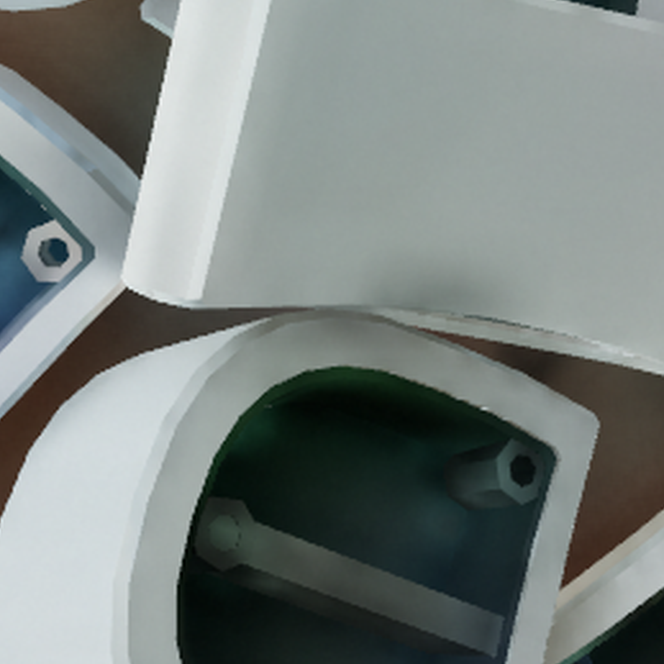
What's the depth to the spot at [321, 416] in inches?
6.3
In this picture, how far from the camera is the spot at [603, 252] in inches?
5.0
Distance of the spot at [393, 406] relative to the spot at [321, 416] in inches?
0.3
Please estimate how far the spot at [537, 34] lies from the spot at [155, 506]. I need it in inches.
1.9
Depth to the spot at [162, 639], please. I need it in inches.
5.4
